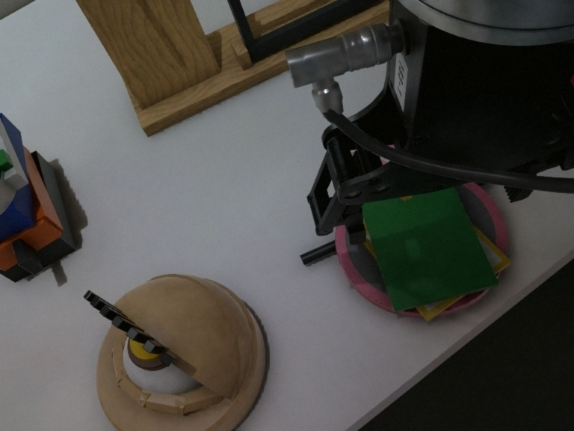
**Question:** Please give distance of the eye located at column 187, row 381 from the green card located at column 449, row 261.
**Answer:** ~14.5 cm

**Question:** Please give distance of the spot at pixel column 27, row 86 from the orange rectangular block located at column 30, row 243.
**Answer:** ~19.5 cm

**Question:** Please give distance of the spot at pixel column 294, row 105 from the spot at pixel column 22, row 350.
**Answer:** ~23.9 cm

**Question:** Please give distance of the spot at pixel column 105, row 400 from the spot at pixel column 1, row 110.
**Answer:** ~29.2 cm

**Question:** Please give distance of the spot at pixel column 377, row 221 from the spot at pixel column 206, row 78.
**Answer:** ~18.1 cm

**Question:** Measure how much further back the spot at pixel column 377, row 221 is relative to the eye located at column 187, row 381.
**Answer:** ~4.3 cm

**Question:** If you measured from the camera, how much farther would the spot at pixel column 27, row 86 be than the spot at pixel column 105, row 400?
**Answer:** ~17.9 cm

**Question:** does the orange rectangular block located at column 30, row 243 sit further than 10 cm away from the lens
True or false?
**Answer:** true

